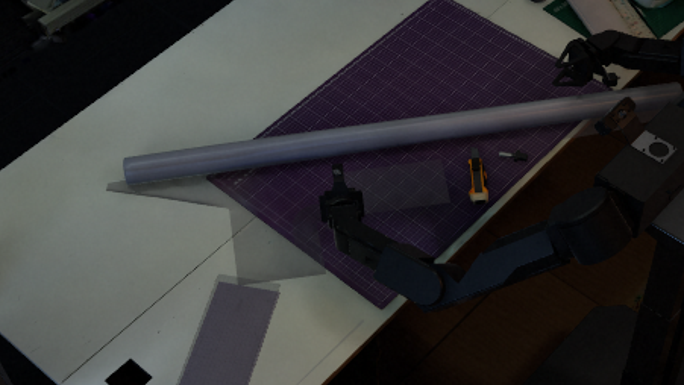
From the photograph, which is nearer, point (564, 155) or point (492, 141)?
point (492, 141)

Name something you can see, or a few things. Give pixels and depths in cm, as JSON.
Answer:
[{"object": "clear ruler", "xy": [232, 331], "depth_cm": 260.8}]

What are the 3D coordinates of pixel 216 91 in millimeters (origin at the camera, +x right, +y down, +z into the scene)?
(-337, -270, 3093)

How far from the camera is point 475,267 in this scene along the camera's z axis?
2.349 metres

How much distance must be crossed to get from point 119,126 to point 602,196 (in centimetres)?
137.8

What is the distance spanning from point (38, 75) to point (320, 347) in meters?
2.229

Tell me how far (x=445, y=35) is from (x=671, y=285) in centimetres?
105.5

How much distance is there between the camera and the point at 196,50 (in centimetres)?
319.8

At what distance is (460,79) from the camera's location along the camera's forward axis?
120.33 inches

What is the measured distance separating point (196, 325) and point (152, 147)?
0.567 m

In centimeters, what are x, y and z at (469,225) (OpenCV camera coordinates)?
(30.4, 7.8, 275.2)

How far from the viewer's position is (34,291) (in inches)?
107.04

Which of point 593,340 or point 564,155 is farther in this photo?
point 564,155

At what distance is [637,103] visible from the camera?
2.894 meters

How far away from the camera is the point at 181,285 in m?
2.702

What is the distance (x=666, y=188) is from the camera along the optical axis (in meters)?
2.276

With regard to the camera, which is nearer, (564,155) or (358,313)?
(358,313)

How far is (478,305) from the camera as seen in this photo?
11.810 feet
